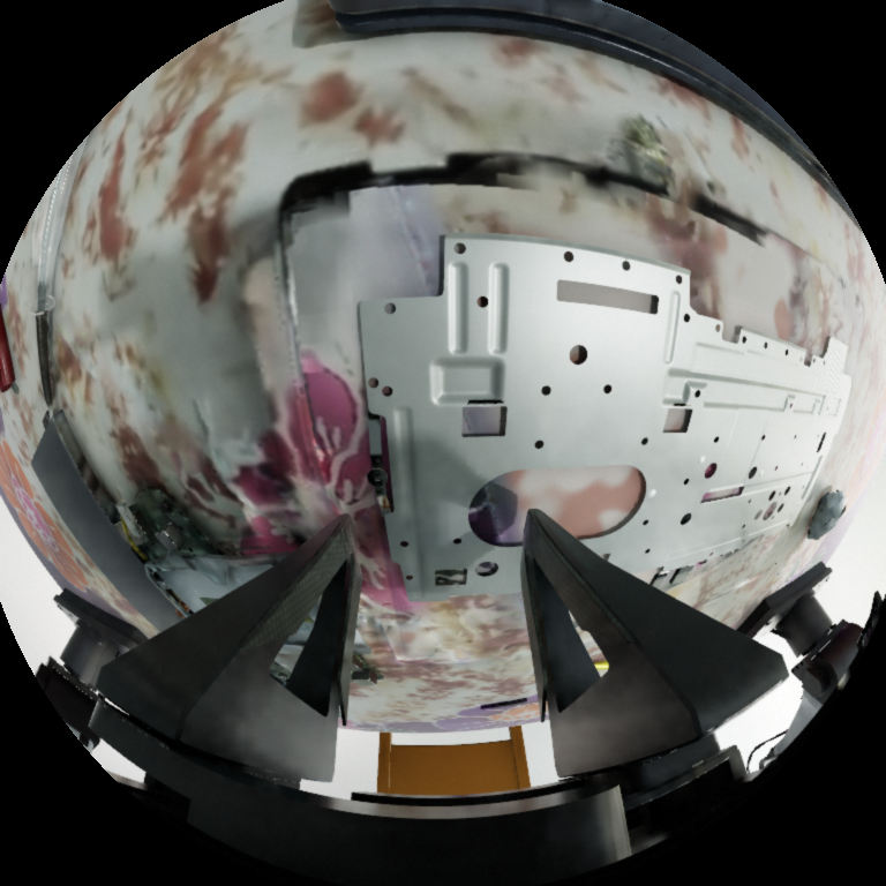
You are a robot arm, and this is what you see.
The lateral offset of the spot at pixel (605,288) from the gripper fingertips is 46mm to the right.
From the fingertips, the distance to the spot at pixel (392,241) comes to 82mm.
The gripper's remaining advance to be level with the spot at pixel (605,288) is 14mm.
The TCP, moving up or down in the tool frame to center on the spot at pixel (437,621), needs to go 70mm down.
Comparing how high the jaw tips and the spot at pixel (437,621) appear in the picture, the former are higher.
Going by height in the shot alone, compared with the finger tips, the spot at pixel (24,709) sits lower.
